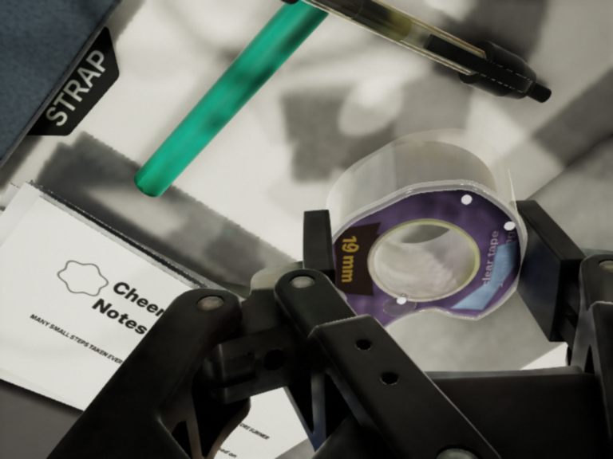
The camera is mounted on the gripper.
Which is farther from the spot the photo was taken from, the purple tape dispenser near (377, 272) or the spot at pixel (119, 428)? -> purple tape dispenser near (377, 272)
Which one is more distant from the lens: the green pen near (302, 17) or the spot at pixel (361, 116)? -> spot at pixel (361, 116)
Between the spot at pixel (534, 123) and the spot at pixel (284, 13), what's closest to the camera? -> spot at pixel (284, 13)
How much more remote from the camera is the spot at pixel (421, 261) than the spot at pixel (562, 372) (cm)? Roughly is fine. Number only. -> 8
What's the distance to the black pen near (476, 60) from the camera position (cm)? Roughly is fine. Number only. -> 16
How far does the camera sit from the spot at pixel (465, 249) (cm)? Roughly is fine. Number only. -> 17
